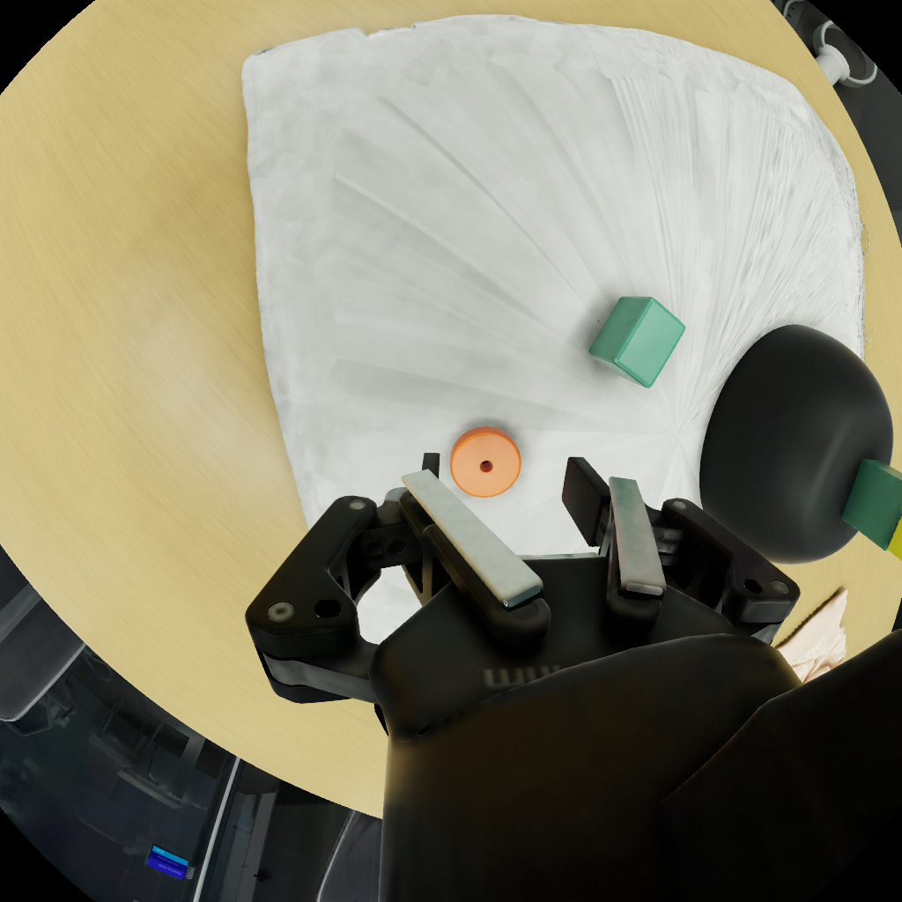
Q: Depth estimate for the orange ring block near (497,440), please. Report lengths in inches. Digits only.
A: 7.5
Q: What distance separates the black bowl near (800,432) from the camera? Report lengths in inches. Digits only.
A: 5.8
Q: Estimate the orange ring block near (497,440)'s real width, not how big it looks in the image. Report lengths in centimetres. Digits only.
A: 3.6
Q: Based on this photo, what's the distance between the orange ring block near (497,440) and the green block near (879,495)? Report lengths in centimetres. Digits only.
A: 22.0
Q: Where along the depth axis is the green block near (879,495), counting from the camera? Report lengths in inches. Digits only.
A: 4.7
